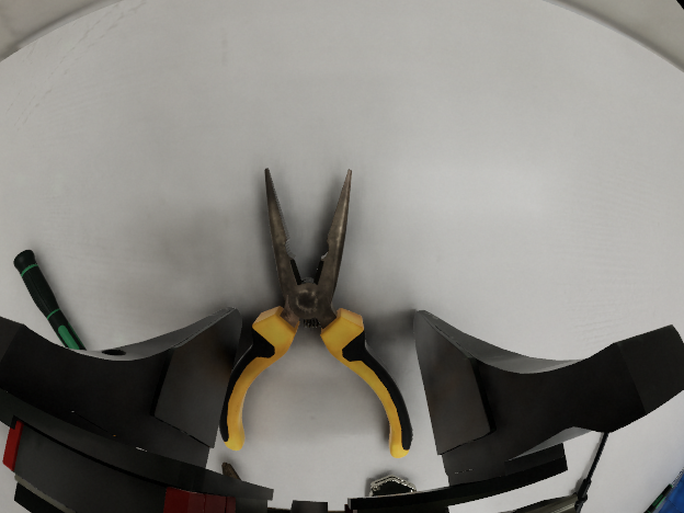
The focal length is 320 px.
I'd like the distance from the camera to the pliers at (349, 329). (in cm) No need to be exact. Digits only.
Answer:
13
Estimate the distance between the camera and the spot at (67, 231). (in cm) No need to be exact. Digits only.
Answer:
15
What distance separates the pliers at (349, 329) from the spot at (543, 292) in cm? No need to be exact. Digits only.
Answer:
11
Estimate the distance between the camera and the spot at (379, 385). (in cm) No need to be exact. Digits only.
Answer:
14
Work out how much farther the spot at (543, 292) lies from the camera than the spot at (504, 374) does. (in cm) No need to be exact. Digits only.
Answer:
8
How far is it from the spot at (67, 231) over to the spot at (379, 385) in cm? No need to be exact. Digits only.
Answer:
20
Now find how far the spot at (200, 50) is from the spot at (619, 92). (in cm) No need to be exact. Digits only.
Answer:
27
Please tell me the depth of the spot at (223, 317) as seen from the camera. (in cm) No need to be exact. Digits only.
Answer:
13
